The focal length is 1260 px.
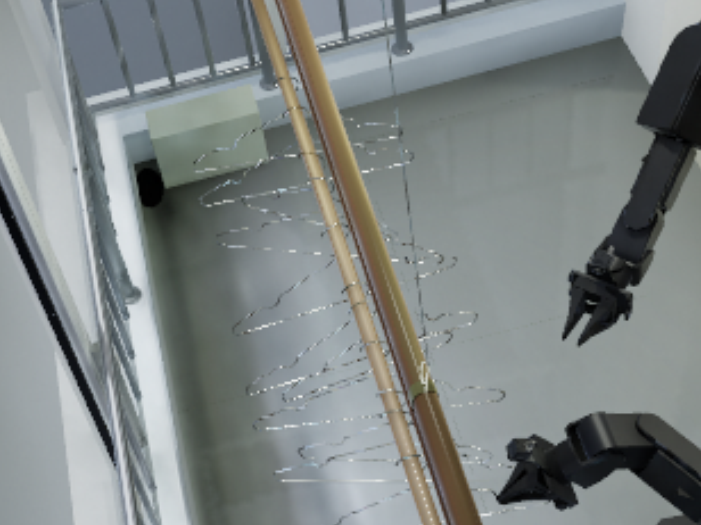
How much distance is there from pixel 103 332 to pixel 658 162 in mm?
1181

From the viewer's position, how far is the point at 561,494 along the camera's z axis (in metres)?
1.797

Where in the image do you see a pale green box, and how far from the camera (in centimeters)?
(228, 114), 361.5 centimeters

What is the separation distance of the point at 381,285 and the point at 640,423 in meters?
0.455

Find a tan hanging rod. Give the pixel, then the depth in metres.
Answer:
(415, 471), 1.736 metres

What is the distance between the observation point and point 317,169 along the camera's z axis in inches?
84.88

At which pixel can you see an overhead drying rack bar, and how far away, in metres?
(383, 285), 1.591 metres

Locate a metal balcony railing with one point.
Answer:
[89,192]

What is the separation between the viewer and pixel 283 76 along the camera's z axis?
7.633 feet

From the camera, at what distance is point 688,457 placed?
1769 millimetres

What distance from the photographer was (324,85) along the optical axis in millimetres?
1845

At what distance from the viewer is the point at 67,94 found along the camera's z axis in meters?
3.125

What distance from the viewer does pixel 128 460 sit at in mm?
2402

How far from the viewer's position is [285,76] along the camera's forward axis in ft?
7.632

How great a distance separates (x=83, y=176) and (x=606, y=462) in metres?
1.586

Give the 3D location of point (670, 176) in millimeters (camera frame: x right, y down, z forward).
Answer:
(485, -129, 2022)

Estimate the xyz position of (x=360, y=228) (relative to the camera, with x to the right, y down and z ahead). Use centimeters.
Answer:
(1.2, -4.4, 166.1)
